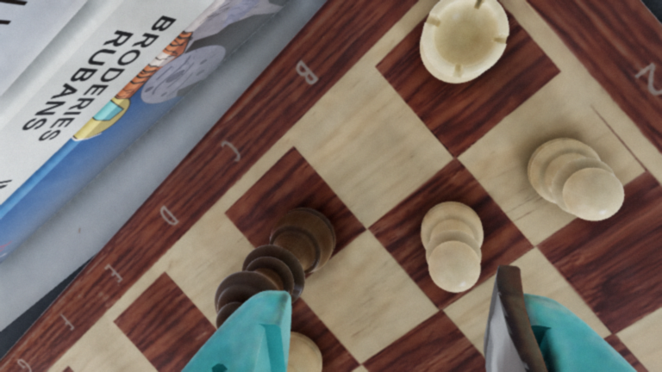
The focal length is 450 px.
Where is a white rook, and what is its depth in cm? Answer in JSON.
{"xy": [464, 52], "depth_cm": 7.8}
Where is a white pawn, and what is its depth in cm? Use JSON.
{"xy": [444, 222], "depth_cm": 11.0}
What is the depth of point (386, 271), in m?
0.126
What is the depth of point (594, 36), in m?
0.100
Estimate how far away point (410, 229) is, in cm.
12.1
